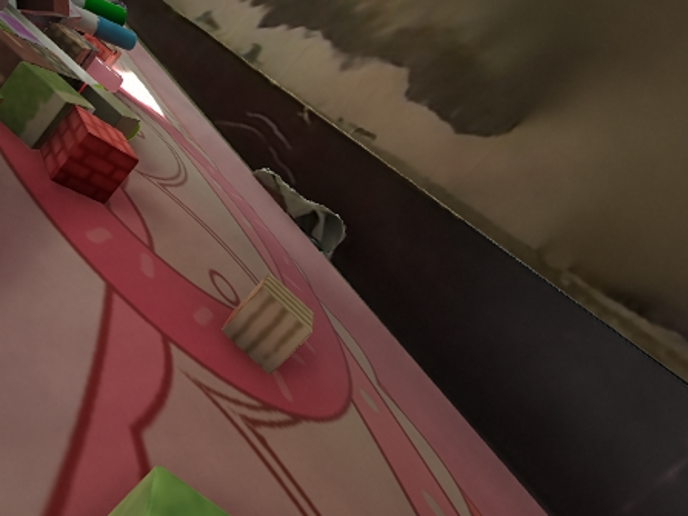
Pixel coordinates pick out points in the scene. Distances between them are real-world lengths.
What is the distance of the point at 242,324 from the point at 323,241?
0.946 feet

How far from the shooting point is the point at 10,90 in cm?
12.5

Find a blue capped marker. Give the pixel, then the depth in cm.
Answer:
(100, 25), 27.1 cm

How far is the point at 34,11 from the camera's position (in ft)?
0.675

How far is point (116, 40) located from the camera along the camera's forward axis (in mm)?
283

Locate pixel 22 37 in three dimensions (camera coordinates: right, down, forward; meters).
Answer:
(-0.117, -0.080, 0.144)

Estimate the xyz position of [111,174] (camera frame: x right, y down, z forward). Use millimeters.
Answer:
(-74, -26, 135)

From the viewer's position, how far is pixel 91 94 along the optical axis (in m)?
0.167

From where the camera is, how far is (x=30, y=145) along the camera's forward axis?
0.422 ft

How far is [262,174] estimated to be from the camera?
1.517 feet

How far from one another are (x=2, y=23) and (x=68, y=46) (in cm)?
8.8

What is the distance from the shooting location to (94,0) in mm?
269

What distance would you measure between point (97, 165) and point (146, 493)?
4.39 inches

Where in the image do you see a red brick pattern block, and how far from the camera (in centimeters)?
[85,145], 12.4 centimeters

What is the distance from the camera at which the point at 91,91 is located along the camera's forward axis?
166 mm
